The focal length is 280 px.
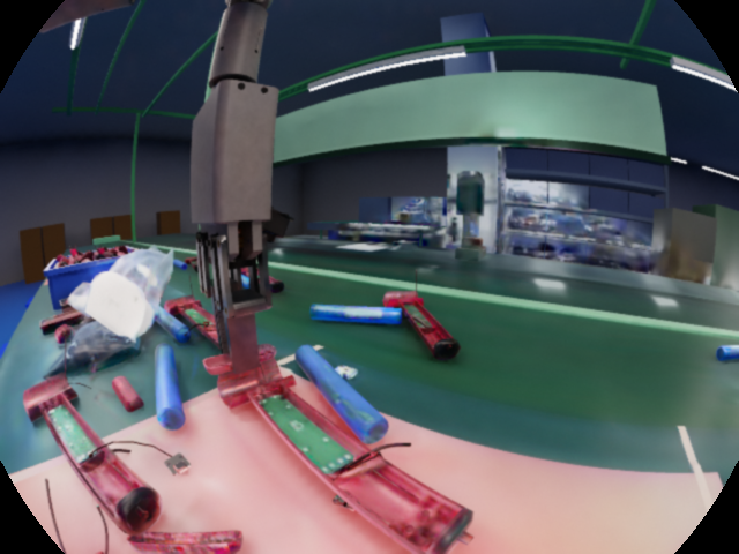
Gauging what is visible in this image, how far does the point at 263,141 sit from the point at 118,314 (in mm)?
321

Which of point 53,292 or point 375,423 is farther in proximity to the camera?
point 53,292

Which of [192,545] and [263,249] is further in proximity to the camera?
[263,249]

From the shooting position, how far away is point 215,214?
152 millimetres

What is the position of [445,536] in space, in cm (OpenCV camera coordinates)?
(3.2, 11.0, 8.2)

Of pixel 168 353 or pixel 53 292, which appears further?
pixel 53 292

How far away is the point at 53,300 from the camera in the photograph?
1.169 feet

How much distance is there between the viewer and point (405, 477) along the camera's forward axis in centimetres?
12.9

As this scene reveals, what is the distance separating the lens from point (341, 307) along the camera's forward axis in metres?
0.433

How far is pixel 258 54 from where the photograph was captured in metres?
0.165

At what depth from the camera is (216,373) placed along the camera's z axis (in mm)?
198

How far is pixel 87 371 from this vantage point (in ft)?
0.673

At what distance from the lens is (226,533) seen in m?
0.094

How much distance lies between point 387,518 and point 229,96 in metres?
0.258

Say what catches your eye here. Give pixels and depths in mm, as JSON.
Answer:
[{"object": "white plastic bag", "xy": [133, 292], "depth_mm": 294}]

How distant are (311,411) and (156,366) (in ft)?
0.583

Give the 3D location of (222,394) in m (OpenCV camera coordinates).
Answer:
(-0.136, 0.108, 0.223)

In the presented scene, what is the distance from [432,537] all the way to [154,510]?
14.9 cm
